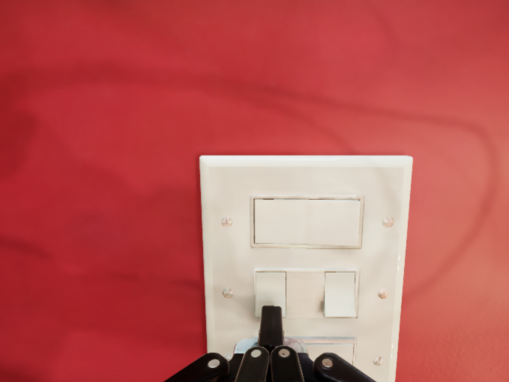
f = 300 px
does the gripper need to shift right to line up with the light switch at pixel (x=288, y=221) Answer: Yes.
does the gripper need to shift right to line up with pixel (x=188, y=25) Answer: No.
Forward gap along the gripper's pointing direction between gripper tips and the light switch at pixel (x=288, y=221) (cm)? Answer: Approximately 0.5 centimetres.
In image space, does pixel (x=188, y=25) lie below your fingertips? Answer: No.
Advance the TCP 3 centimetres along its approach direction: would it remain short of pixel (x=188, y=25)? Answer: No.
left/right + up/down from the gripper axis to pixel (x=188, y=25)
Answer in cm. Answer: 4.5 centimetres left, then 16.8 centimetres up.
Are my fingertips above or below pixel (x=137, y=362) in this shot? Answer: Above.
